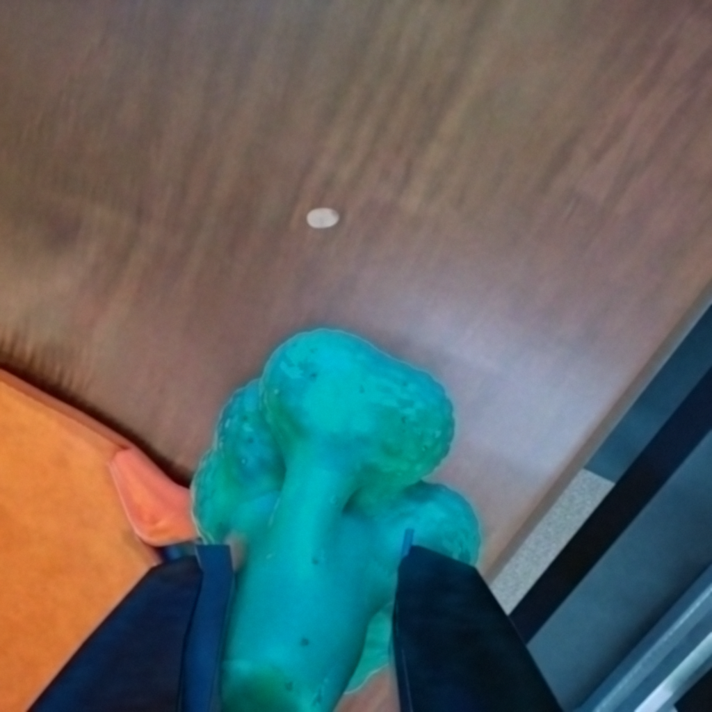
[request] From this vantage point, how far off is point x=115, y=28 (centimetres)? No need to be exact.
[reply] approx. 10 centimetres
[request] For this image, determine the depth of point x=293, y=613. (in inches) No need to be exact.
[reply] approx. 3 inches
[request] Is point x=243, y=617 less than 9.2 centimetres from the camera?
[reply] yes
